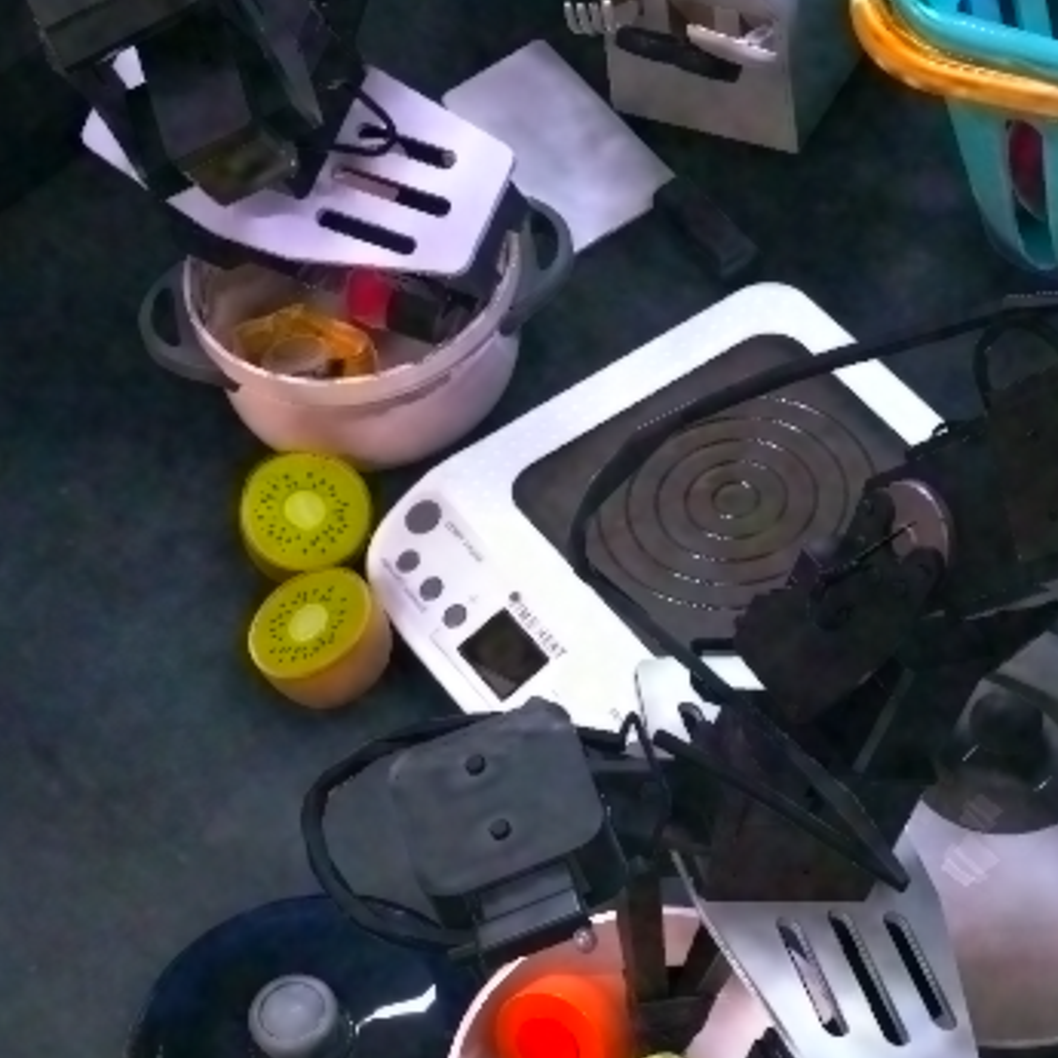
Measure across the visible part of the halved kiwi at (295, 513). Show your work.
Real size ≈ 4.6 cm
Endpoints: (239, 527), (370, 495)
Size in the image = √((370 - 239)² + (527 - 495)²) = 135 px
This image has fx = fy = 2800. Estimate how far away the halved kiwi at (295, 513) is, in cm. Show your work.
Distance = focal length · real size / size in the image = 2800 · 4.6 / 135 = 95.4 cm
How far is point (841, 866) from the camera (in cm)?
69.4
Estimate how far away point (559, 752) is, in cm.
66.7
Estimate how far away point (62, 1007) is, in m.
0.873
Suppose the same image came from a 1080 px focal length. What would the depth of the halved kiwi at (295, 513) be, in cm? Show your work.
Distance = focal length · real size / size in the image = 1080 · 4.6 / 135 = 36.8 cm
